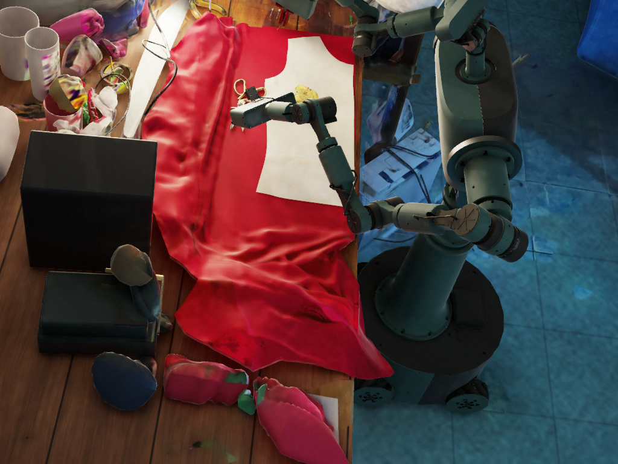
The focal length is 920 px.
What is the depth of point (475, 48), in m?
2.006
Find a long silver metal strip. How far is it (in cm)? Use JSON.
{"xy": [146, 74], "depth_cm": 247.2}
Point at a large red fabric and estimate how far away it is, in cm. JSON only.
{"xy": [199, 162], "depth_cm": 234.6}
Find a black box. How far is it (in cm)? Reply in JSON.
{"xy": [76, 201], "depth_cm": 191.3}
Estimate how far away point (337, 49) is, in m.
2.708
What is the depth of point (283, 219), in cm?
231.3
